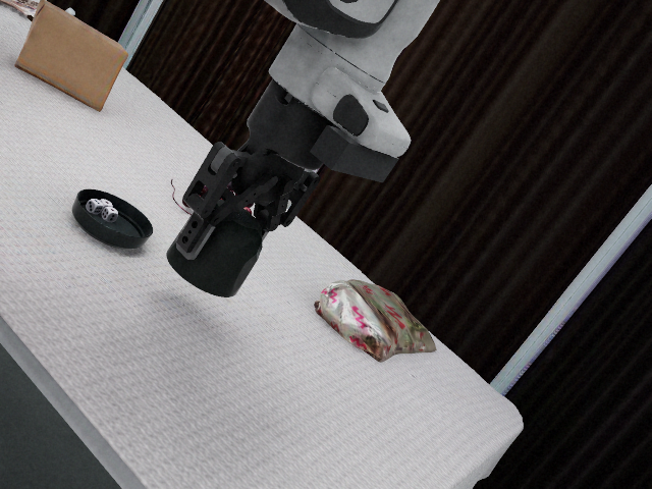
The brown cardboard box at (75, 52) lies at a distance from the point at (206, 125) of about 19.9 inches.
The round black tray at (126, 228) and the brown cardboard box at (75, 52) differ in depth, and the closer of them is the round black tray.
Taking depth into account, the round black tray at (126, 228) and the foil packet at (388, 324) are 13.0 inches apart.
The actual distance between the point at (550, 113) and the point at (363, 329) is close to 21.6 inches.
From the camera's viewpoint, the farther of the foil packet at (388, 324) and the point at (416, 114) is the point at (416, 114).
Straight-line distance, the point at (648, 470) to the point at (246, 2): 41.9 inches.
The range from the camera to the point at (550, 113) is 47.5 inches.
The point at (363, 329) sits 34.4 inches from the camera.
